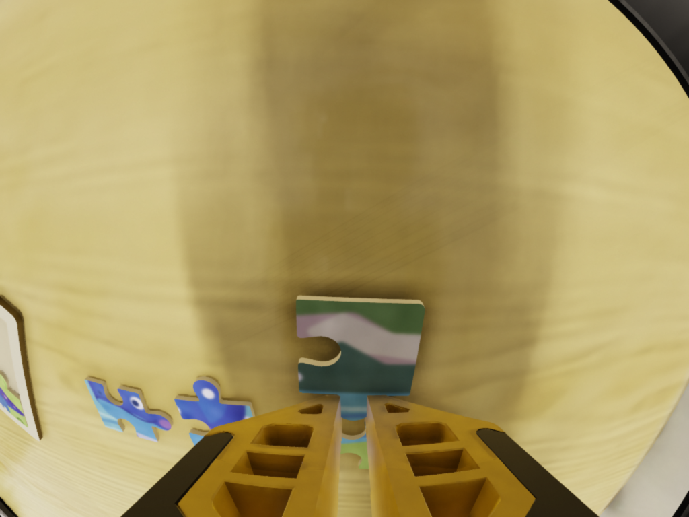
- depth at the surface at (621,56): 2.6 in
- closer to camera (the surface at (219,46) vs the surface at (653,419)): the surface at (219,46)
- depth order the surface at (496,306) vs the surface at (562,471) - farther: the surface at (562,471)
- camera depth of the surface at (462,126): 3.0 in
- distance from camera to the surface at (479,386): 4.0 in
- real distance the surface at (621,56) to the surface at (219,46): 4.5 in
